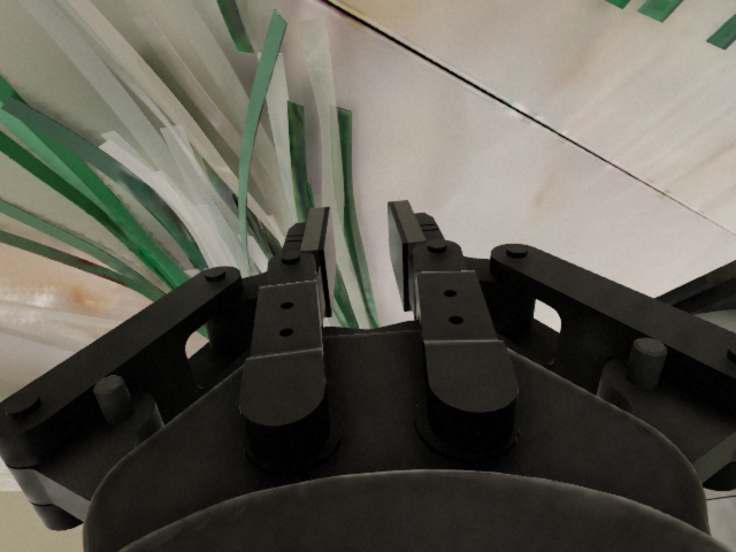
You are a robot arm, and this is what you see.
How much is the distance from the translucent plastic strip seen at <331, 151> to the translucent grey strip seen at <238, 105>, in cm? Answer in JSON. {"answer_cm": 4.3}
How far away from the viewer does the long translucent strip seen at <56, 345> sit, in cm? Answer in JSON. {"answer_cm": 36.6}
How much distance separates the camera from the long whitish strip seen at <81, 61>, in cm? Answer in JSON. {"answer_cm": 17.0}
Looking at this photo, what's the depth of the translucent plastic strip seen at <331, 151>, in cm? Answer in JSON. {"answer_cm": 20.1}
Could you estimate how far the translucent grey strip seen at <238, 105> is from the camera, in cm? Answer in JSON. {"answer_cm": 19.1}
